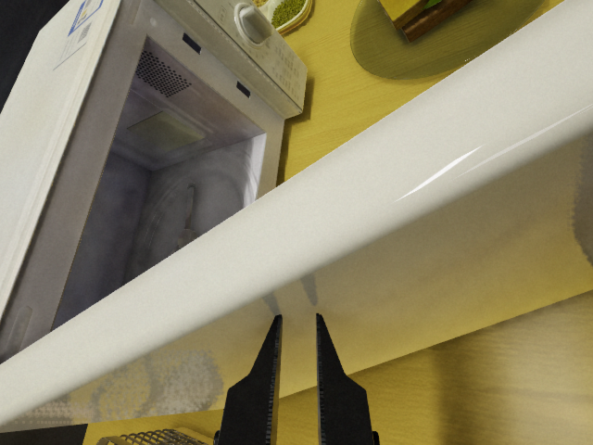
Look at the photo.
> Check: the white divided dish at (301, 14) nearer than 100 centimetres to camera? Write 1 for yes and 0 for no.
1
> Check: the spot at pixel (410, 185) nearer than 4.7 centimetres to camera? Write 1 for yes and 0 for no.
0
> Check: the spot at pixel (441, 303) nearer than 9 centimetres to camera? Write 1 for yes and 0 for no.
0
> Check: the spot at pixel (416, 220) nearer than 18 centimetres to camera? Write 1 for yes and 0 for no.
1
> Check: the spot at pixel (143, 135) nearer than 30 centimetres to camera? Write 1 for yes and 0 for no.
0
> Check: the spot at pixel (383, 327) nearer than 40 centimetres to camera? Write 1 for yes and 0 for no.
1
